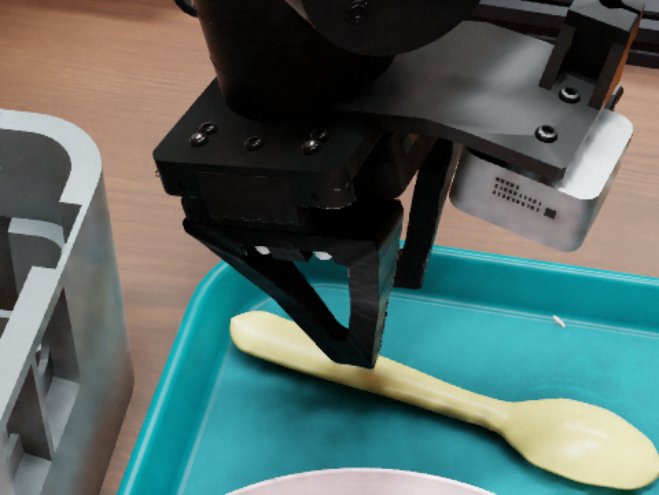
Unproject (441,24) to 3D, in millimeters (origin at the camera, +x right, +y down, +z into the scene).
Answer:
(28, -56, 444)

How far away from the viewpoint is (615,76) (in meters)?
0.514

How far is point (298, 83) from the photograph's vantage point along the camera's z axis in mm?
518

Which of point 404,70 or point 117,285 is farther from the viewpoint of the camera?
point 117,285

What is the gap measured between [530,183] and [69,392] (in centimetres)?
16.6

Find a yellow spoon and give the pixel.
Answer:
(608, 444)

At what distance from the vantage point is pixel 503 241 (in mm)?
696

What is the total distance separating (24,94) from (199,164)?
261mm

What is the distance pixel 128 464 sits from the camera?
1.927 ft

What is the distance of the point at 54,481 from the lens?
54.7 centimetres

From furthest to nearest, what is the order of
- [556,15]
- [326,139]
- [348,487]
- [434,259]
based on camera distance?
[556,15]
[434,259]
[348,487]
[326,139]

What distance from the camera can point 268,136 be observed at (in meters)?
0.523

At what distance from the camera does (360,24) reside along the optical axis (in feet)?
1.421

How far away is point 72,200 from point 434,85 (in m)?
0.123

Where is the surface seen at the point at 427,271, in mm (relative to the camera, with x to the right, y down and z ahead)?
(37, 9, 663)

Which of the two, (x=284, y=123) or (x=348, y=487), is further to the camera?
(x=348, y=487)

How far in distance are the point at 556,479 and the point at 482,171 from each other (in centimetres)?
14.5

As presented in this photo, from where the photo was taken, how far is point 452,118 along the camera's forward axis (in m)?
0.503
